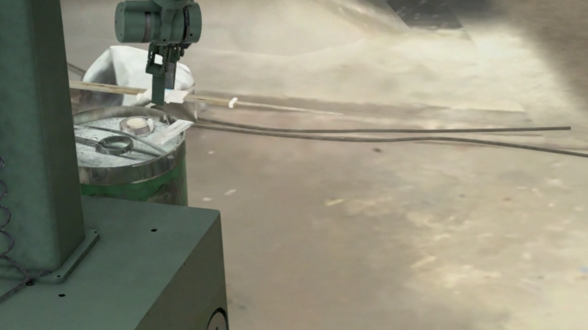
<question>Between the spot at 122,127 and the grey flat plate located at 166,137, how far is it in m? Round it.</question>
<answer>Roughly 0.1 m in a straight line.</answer>
<question>Estimate the distance from the camera to the spot at 573,154. Give it in m. Round it.</question>
<answer>It's roughly 4.8 m from the lens.</answer>
<question>Judging from the image, how far is the spot at 573,154 from the spot at 134,281 in m? Round it.</question>
<answer>1.4 m or so.</answer>
